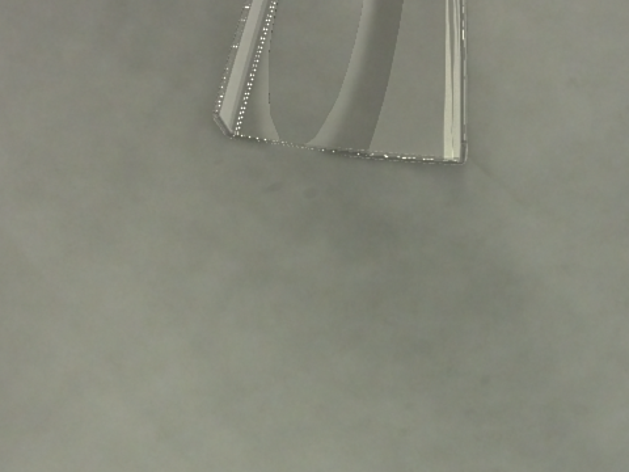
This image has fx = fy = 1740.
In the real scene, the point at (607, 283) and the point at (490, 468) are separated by 0.07 m, point to point.
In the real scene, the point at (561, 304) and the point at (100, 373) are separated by 0.14 m, point to point.
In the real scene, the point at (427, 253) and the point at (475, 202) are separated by 0.02 m, point to point.
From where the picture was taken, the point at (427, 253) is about 0.54 m away.
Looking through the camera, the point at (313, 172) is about 0.54 m away.
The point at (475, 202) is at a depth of 0.54 m.
